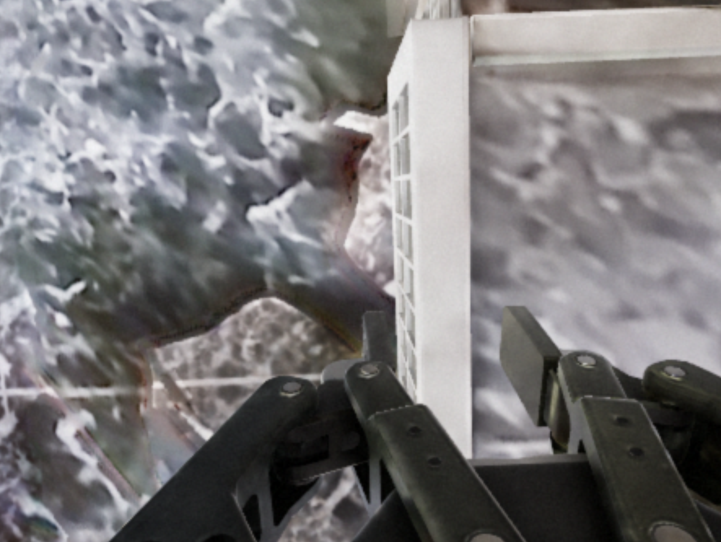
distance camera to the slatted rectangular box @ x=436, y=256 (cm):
17.9
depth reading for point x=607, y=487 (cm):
7.7
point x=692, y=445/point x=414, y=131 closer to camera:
point x=692, y=445
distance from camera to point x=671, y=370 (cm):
11.4
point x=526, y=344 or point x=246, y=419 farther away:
point x=526, y=344
